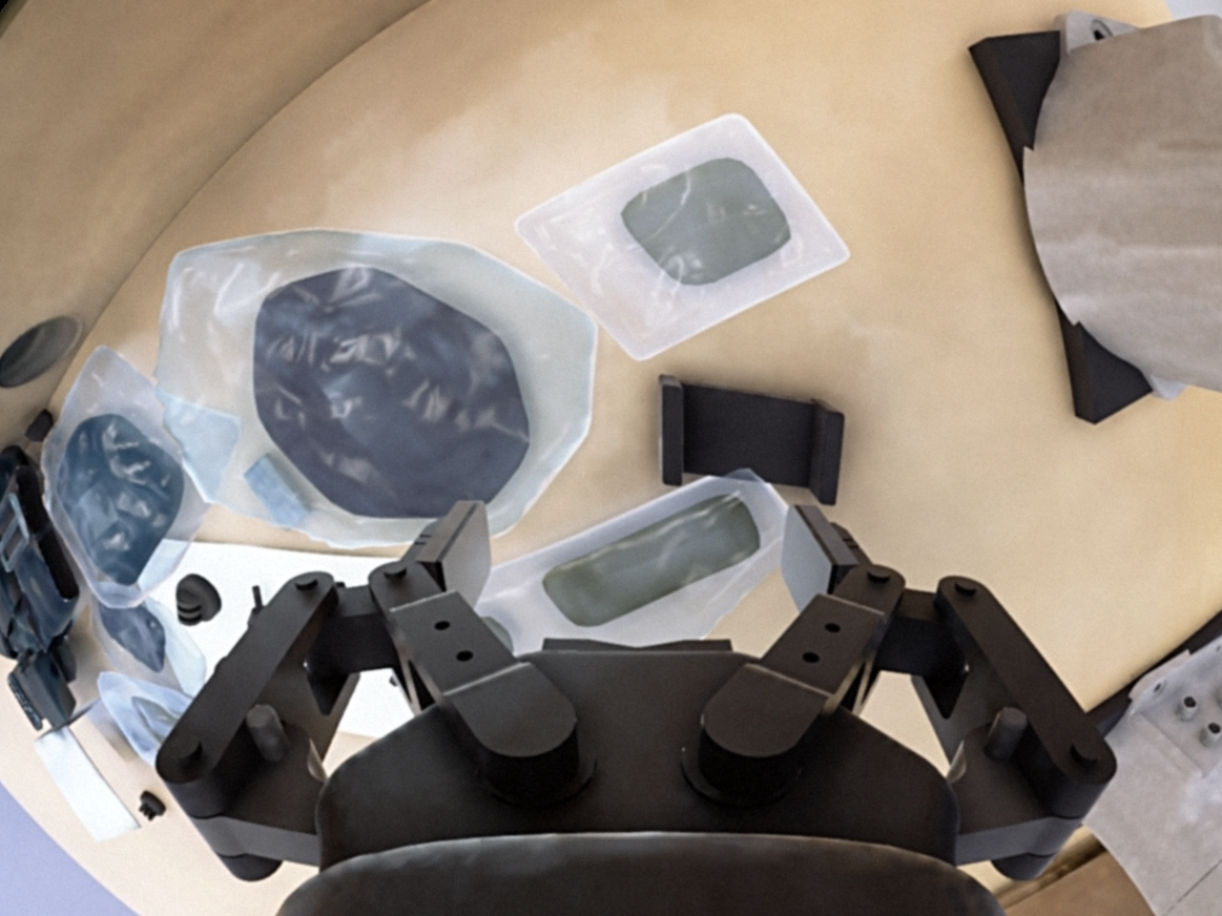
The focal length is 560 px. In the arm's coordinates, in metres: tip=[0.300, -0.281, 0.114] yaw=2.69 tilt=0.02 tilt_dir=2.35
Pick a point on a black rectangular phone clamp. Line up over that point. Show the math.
Black rectangular phone clamp: at (793, 450)
Going straight down, the gripper lands at: (633, 458)
Offset right in the picture: about 0.059 m
Offset up in the picture: about 0.006 m
Picture right, in the arm's axes = (cos(yaw), sin(yaw)) = (cos(2.69), sin(2.69)) = (-0.900, 0.436)
Picture up, in the arm's axes = (-sin(yaw), cos(yaw)) = (-0.436, -0.900)
Move = offset right * picture right + offset up * picture up = 0.059 * (-0.900, 0.436) + 0.006 * (-0.436, -0.900) = (-0.056, 0.020) m
New position = tip + move = (0.300, -0.281) + (-0.056, 0.020) = (0.244, -0.261) m
Length of the move = sqrt((-0.056)^2 + 0.020^2) = 0.059 m
Lined up already (within 0.02 m)? 0.059 >= 0.02, so no
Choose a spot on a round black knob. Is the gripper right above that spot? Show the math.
Round black knob: at (194, 609)
Going straight down, the gripper lands at: (633, 458)
Offset right in the picture: about -0.220 m
Offset up in the picture: about -0.069 m
Picture right, in the arm's axes = (cos(yaw), sin(yaw)) = (cos(2.69), sin(2.69)) = (-0.900, 0.436)
Picture up, in the arm's axes = (-sin(yaw), cos(yaw)) = (-0.436, -0.900)
Move = offset right * picture right + offset up * picture up = -0.220 * (-0.900, 0.436) + (-0.069) * (-0.436, -0.900) = (0.228, -0.034) m
New position = tip + move = (0.300, -0.281) + (0.228, -0.034) = (0.528, -0.315) m
Length of the move = sqrt(0.228^2 + (-0.034)^2) = 0.231 m
Lined up (within 0.02 m)? 0.231 >= 0.02, so no
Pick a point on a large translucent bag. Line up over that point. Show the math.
Large translucent bag: at (410, 374)
Going straight down, the gripper lands at: (633, 458)
Offset right in the picture: about -0.074 m
Offset up in the picture: about 0.038 m
Picture right, in the arm's axes = (cos(yaw), sin(yaw)) = (cos(2.69), sin(2.69)) = (-0.900, 0.436)
Picture up, in the arm's axes = (-sin(yaw), cos(yaw)) = (-0.436, -0.900)
Move = offset right * picture right + offset up * picture up = -0.074 * (-0.900, 0.436) + 0.038 * (-0.436, -0.900) = (0.050, -0.066) m
New position = tip + move = (0.300, -0.281) + (0.050, -0.066) = (0.350, -0.347) m
Length of the move = sqrt(0.050^2 + (-0.066)^2) = 0.083 m
Lined up already (within 0.02 m)? 0.083 >= 0.02, so no
